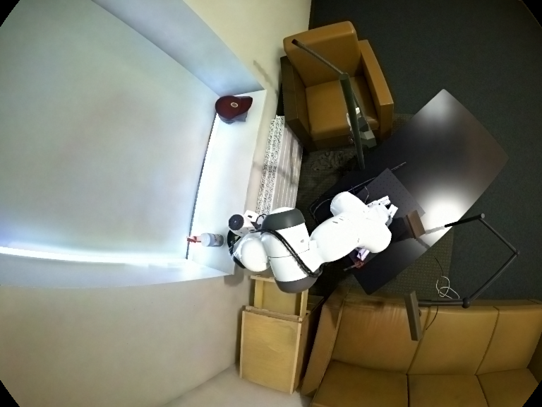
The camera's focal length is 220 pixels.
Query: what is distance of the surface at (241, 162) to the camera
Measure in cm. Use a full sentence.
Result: The distance from the camera to the surface at (241, 162) is 145.1 centimetres.
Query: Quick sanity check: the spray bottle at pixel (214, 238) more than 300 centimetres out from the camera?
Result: no
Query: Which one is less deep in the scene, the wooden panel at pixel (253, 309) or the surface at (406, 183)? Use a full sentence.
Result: Of the wooden panel at pixel (253, 309) and the surface at (406, 183), the lower depth value goes to the surface at (406, 183).
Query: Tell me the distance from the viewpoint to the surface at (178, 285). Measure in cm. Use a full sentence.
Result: The scene depth at the surface at (178, 285) is 95.1 centimetres.
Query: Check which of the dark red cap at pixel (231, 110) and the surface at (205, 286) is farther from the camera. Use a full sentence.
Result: Of the dark red cap at pixel (231, 110) and the surface at (205, 286), the one sitting further away is the dark red cap at pixel (231, 110).
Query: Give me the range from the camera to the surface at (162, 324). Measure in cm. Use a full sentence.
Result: Measured from the camera, the surface at (162, 324) is 85.1 centimetres away.
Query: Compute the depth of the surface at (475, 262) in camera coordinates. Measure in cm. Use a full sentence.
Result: The distance from the camera to the surface at (475, 262) comes out to 127.0 centimetres.
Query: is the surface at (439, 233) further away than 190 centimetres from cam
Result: no
